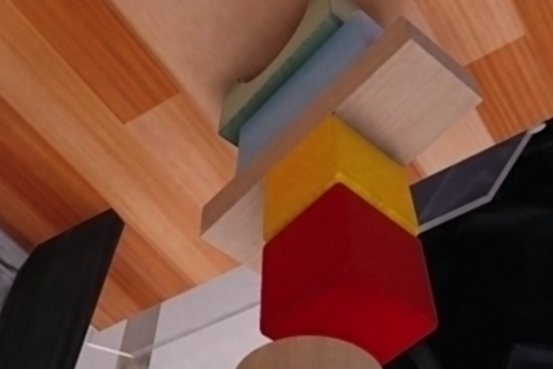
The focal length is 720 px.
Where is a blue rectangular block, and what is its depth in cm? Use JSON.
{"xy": [307, 82], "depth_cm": 22.5}
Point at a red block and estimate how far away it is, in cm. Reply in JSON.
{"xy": [319, 277], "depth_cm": 15.5}
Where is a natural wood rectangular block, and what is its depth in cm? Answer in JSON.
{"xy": [422, 106], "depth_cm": 19.8}
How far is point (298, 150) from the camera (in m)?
0.200
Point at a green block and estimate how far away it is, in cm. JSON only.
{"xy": [242, 107], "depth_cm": 24.8}
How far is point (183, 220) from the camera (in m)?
0.314
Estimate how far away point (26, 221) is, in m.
0.312
